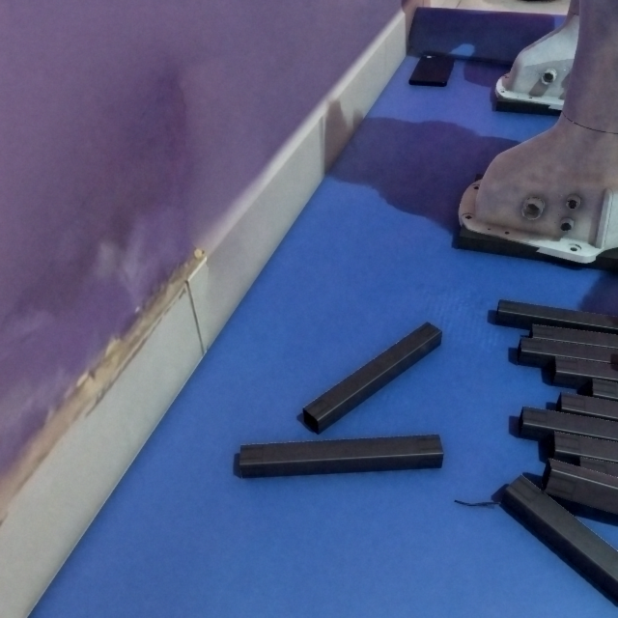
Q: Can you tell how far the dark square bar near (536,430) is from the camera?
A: 48.4 cm
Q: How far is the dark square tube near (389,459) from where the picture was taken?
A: 46.6 cm
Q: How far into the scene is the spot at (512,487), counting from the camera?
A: 43.8 cm
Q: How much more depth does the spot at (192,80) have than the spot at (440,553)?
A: 7.8 cm
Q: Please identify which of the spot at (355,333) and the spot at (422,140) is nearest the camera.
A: the spot at (355,333)
